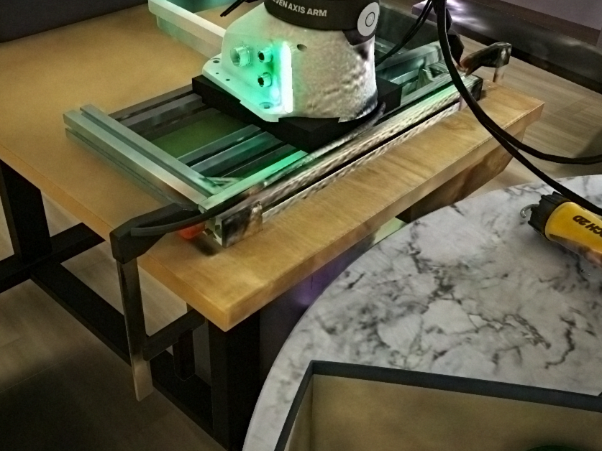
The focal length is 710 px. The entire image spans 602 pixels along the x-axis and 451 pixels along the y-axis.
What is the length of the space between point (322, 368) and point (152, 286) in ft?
4.534

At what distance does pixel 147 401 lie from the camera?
1.522 metres

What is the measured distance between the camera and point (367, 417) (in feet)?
1.726

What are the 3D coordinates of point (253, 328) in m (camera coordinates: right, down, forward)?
(-0.082, 0.178, 1.232)

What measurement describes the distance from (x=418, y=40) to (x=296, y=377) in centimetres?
62.4

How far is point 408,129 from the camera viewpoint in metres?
0.885

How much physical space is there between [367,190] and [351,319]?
160mm

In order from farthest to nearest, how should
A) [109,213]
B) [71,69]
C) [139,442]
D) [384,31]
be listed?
1. [139,442]
2. [384,31]
3. [71,69]
4. [109,213]

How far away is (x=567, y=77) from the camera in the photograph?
2.069 m

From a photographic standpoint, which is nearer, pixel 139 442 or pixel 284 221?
pixel 284 221

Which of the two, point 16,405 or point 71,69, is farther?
point 16,405

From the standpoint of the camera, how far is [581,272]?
78.4 cm

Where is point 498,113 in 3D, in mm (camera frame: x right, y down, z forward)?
(264, -151, 962)

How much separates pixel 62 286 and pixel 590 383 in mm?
1336

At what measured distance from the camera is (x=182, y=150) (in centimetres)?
83.6

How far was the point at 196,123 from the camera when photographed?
88.9 cm

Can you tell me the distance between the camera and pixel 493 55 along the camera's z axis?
3.393ft

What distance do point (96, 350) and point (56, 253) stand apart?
0.301m

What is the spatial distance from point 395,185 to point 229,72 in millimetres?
250

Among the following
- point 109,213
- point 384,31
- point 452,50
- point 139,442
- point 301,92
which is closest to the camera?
point 452,50

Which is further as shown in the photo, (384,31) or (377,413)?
(384,31)

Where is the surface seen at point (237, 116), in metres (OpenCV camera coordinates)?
(-0.075, -0.129, 0.845)

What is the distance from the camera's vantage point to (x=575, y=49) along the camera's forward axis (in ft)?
7.191
